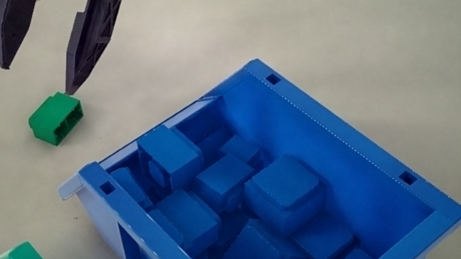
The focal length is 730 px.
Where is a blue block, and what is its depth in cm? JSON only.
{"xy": [176, 152], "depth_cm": 39.2}
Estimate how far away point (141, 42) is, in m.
0.540
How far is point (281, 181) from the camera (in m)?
0.383
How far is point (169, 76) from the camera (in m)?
0.514
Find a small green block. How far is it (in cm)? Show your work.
Position in the image: (61, 117)
Opposite edges: (37, 138), (72, 97)
Size in pixels = sqrt((72 - 37)**2 + (138 - 97)**2) = 54 px
Real size ~ 3.6 cm
Distance from the camera = focal length * real size / size in pixels = 730 * 3.6 / 54 = 48.7 cm
